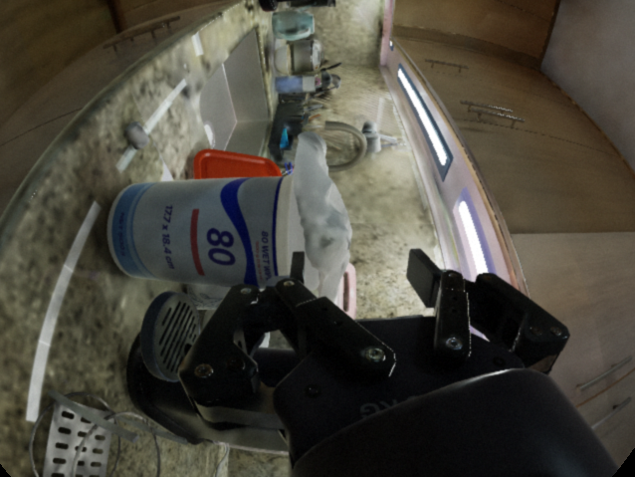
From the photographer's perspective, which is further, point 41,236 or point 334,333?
point 41,236

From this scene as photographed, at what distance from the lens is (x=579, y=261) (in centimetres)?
39.8

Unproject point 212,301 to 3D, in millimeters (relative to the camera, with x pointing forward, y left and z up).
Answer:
(393, 163, -99)

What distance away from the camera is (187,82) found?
1.110ft

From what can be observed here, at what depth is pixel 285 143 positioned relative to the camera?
93.1 centimetres

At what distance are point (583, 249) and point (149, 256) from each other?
0.795 metres

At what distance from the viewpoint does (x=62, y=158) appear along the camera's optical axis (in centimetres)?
14.5

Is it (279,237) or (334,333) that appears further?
(279,237)

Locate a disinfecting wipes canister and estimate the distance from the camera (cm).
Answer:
[224, 251], 20.6 cm

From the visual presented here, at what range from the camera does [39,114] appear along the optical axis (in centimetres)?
28.6

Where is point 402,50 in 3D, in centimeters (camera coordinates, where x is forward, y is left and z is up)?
(101.1, -40.7, 87.5)

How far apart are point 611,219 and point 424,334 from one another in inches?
36.37

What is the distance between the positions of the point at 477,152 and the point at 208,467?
93.9cm

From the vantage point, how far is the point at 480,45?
109.2 cm

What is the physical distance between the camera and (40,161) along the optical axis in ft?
0.446

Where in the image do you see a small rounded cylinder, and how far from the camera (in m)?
(138, 138), 0.234 m

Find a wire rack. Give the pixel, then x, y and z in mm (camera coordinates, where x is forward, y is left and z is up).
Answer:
[105, 418], at (122, 150, -133)

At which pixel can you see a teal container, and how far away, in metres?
[284, 26], 0.834 metres

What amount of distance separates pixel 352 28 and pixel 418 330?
1.833 metres

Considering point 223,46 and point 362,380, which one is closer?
point 362,380

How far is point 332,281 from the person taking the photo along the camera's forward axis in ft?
0.640
